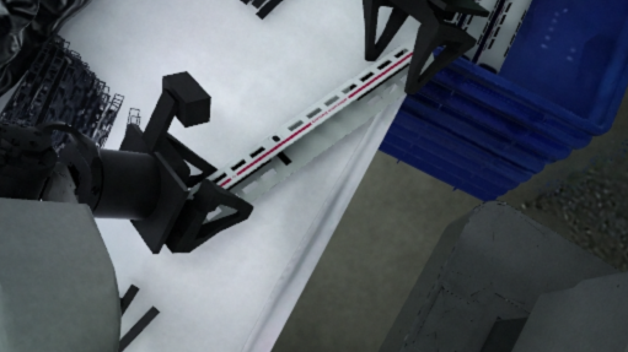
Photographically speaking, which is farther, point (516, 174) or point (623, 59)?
point (516, 174)

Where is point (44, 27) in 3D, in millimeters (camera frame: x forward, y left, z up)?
(727, 257, 142)

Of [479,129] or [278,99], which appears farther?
[479,129]

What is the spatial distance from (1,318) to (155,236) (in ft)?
0.622

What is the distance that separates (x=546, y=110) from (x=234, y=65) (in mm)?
504

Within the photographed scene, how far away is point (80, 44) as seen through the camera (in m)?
0.762

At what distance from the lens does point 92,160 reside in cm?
57.7

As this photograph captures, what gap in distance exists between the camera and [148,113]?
2.470ft

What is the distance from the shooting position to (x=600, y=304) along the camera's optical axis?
35.15 inches

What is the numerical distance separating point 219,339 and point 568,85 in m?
0.700

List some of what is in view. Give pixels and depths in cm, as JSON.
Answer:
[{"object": "white train car shell", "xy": [301, 150], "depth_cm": 75.2}, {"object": "dark strip", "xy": [122, 342], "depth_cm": 69.9}]

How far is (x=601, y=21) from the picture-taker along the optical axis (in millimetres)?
1166

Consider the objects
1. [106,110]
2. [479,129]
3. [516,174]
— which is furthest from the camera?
[516,174]

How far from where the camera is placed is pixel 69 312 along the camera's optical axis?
0.478m

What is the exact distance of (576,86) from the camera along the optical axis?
3.731 ft

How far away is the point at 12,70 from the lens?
0.710 meters

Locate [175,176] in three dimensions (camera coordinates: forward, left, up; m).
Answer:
(0.620, 0.114, 0.000)

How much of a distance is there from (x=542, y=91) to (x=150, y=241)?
71.4 cm
